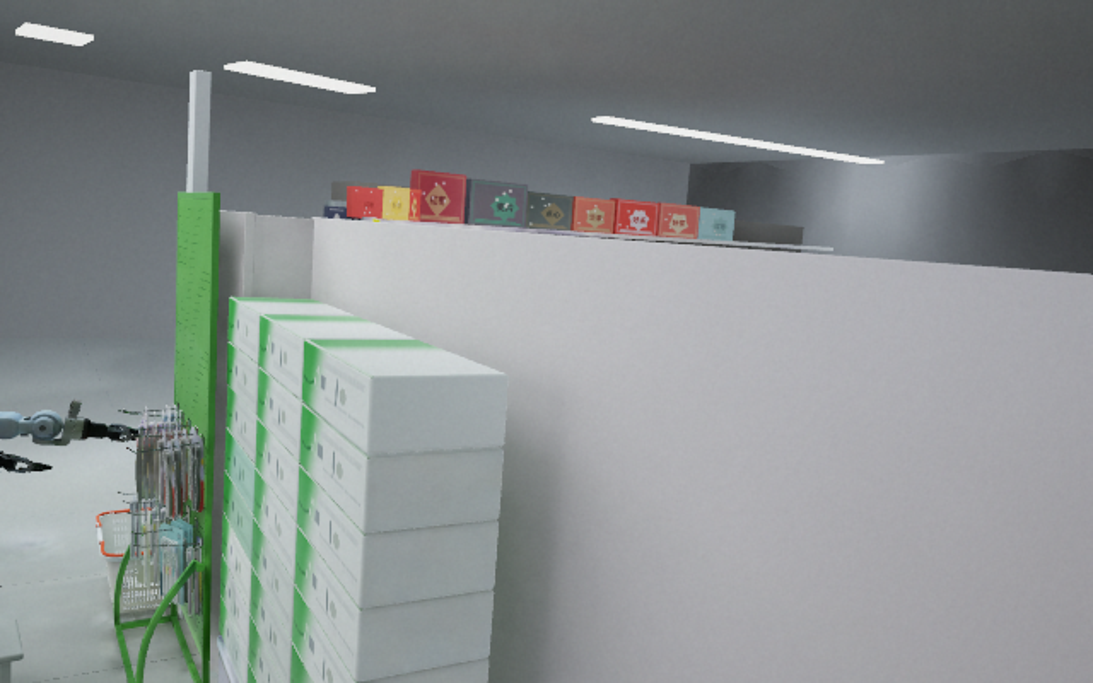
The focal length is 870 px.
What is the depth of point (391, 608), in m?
1.400
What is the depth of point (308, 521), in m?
1.652
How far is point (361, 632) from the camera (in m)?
1.380
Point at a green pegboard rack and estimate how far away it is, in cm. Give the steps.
Position in the image: (200, 246)
Edge pixels: (191, 426), (195, 198)
Size in the image = √((195 - 191)² + (426 - 198)²) = 228 px
Real size ≈ 70.0 cm
Depth = focal length · real size / size in the image = 870 · 70.0 / 228 = 267.1 cm
